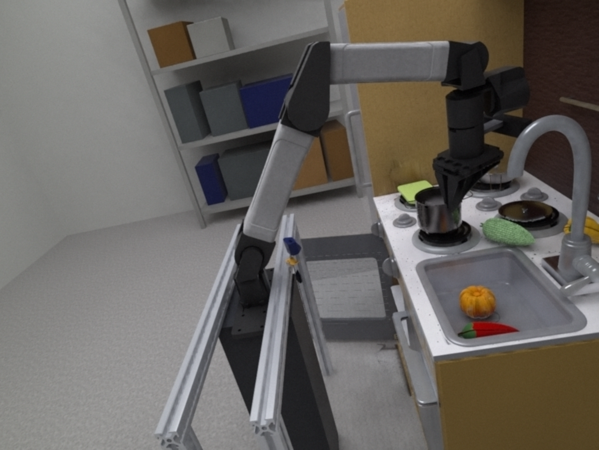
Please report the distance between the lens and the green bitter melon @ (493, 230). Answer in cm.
72.2 cm.

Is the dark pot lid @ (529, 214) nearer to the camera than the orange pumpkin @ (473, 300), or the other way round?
The orange pumpkin.

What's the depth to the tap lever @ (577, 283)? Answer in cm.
55.1 cm.

